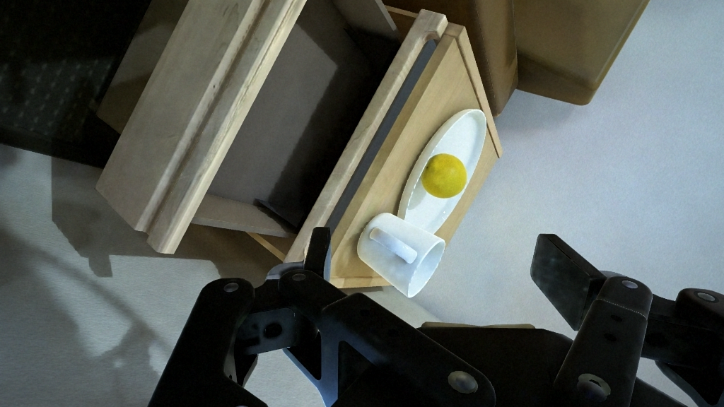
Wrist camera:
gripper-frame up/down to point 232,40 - Up 95mm.
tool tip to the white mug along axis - 237mm.
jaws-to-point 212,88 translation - Left 174mm, up 52mm, forward 222mm.
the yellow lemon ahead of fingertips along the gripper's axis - 354mm.
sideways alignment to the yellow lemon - Right 97mm.
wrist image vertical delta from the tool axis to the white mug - Down 140mm.
